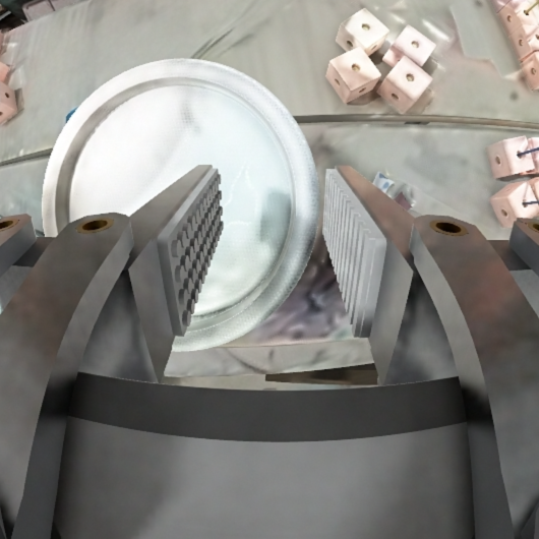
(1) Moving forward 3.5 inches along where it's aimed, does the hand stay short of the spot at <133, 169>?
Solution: no
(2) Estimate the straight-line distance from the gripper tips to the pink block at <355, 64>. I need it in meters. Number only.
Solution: 0.182
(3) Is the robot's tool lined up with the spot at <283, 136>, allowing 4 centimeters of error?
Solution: yes
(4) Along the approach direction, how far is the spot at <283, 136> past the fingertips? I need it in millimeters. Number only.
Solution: 39
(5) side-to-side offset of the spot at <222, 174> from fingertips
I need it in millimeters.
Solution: left by 22
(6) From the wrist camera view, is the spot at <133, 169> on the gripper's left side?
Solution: yes
